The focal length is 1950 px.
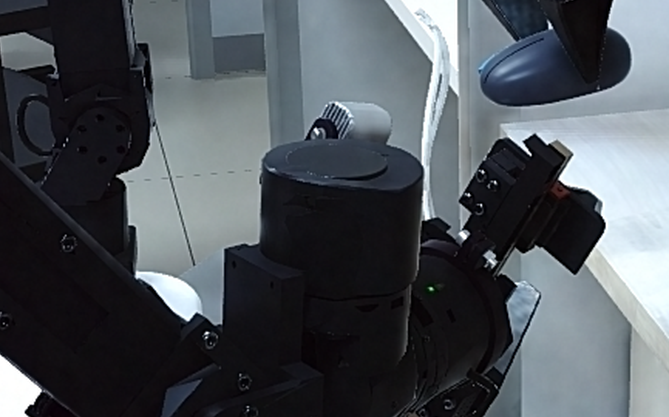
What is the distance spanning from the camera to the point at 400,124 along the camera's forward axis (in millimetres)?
2982

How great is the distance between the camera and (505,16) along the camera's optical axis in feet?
4.167

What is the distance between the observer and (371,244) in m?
0.711

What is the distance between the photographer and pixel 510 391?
1.746m

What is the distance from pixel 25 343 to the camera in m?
0.643

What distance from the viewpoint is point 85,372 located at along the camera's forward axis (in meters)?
0.663

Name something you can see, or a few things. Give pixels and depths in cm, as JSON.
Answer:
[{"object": "mouse", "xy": [549, 82], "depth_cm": 122.6}]

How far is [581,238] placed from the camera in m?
0.811

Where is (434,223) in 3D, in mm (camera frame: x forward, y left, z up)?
(819, -42, -6)

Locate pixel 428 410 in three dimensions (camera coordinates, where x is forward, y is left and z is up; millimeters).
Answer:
(856, -41, -89)

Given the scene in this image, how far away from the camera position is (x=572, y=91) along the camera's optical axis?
123.4 cm
